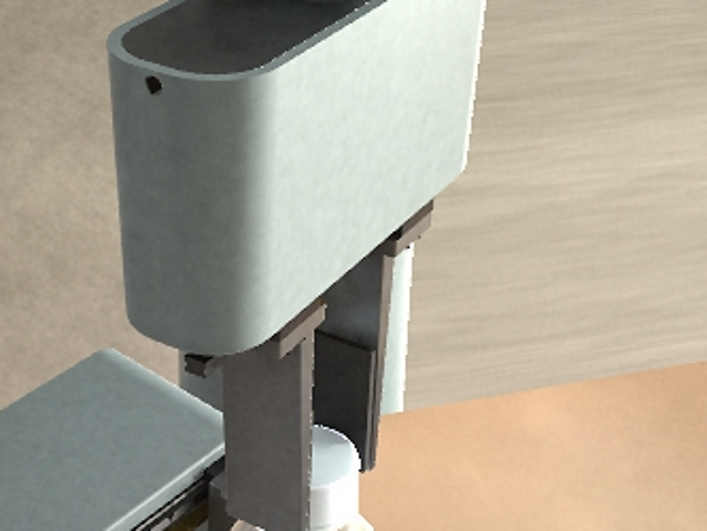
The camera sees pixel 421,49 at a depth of 0.448 m.
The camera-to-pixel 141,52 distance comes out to 0.379 m.
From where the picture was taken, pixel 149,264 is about 0.402 m away.
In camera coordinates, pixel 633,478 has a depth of 0.839 m.
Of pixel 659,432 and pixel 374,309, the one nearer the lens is pixel 374,309.
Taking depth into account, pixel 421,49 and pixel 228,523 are 0.249 m apart.
